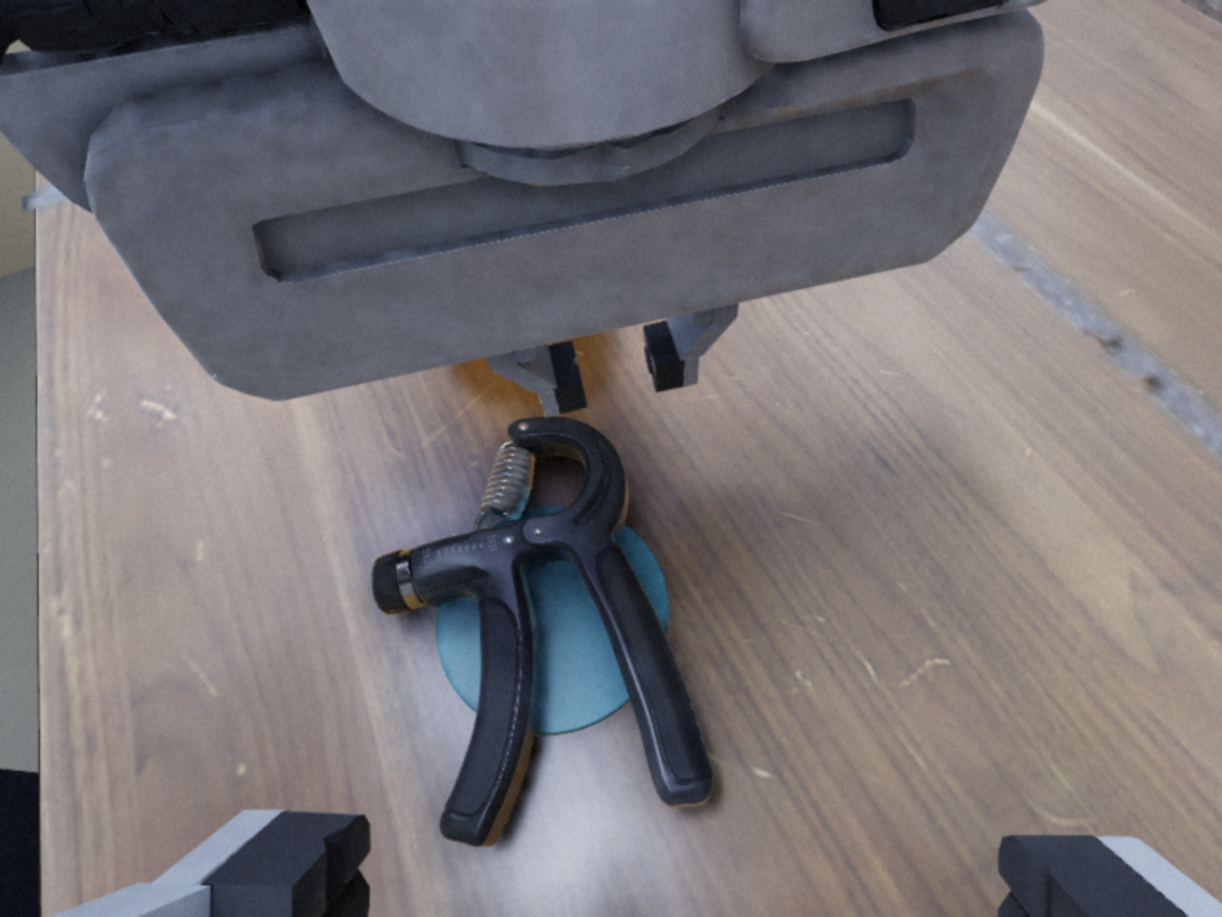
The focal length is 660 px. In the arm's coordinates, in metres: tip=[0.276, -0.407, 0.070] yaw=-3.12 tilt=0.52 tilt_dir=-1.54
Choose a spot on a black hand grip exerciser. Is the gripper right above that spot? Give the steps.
Black hand grip exerciser: pixel (504, 682)
Spot straight below the gripper: (673, 853)
Offset right in the picture: about -0.056 m
Offset up in the picture: about 0.047 m
Picture right, in the arm's axes = (cos(yaw), sin(yaw)) = (cos(-3.12), sin(-3.12)) = (-1.000, -0.022)
Picture up, in the arm's axes = (-sin(yaw), cos(yaw)) = (0.022, -1.000)
Move = offset right * picture right + offset up * picture up = -0.056 * (-1.000, -0.022) + 0.047 * (0.022, -1.000) = (0.057, -0.046) m
New position = tip + move = (0.276, -0.407) + (0.057, -0.046) = (0.333, -0.453) m
Distance to move = sqrt(0.057^2 + (-0.046)^2) = 0.073 m
Lined up (within 0.02 m)? 0.073 >= 0.02, so no
